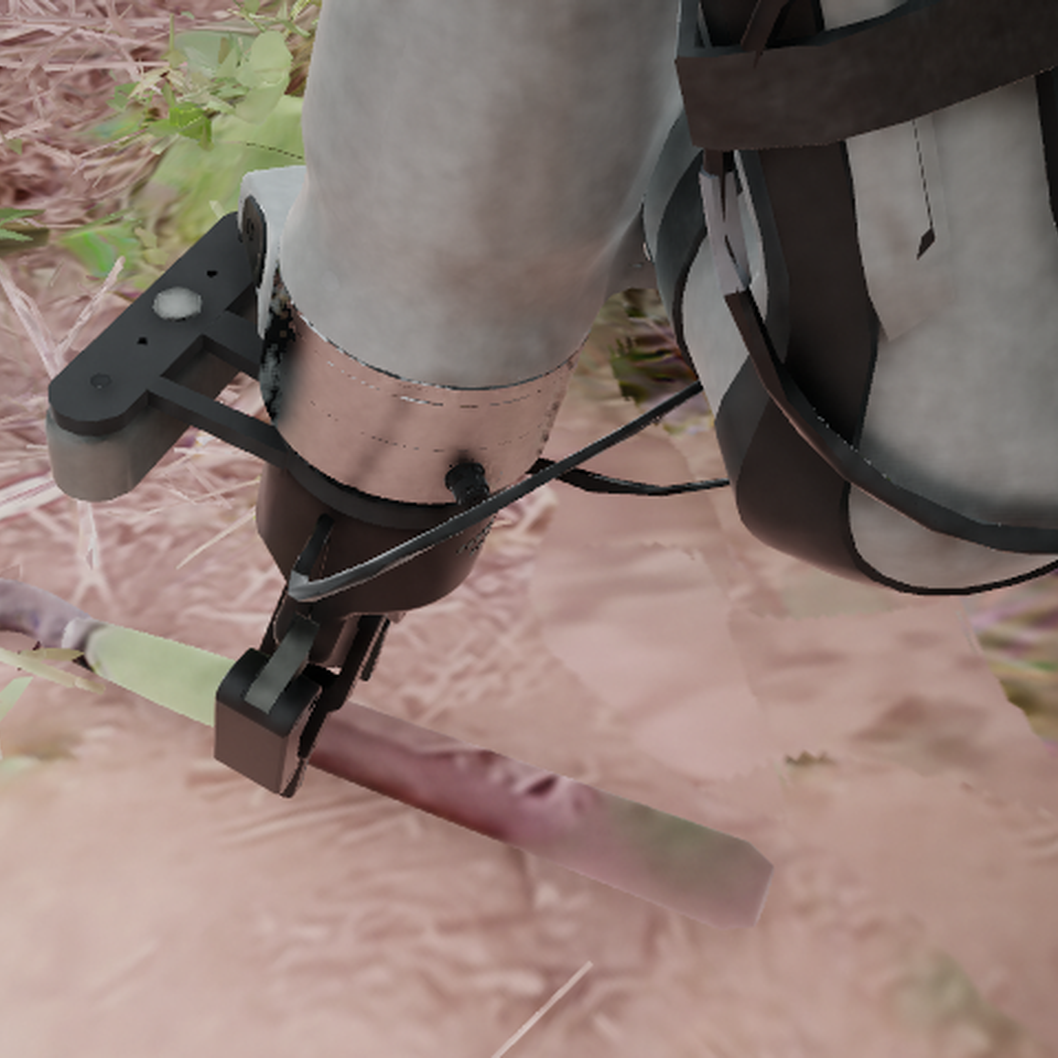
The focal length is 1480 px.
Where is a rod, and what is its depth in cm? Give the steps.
Location: (516, 801)
Endpoints: (528, 852), (559, 775)
Apparent size = sqrt((559 - 528)^2 + (852 - 775)^2) = 83 px
Physical size ≈ 3.0 cm
Depth = focal length * physical size / apparent size = 1480 * 3.0 / 83 = 53.5 cm
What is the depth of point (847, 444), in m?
0.288
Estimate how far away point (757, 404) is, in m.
0.302
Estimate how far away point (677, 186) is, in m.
0.345
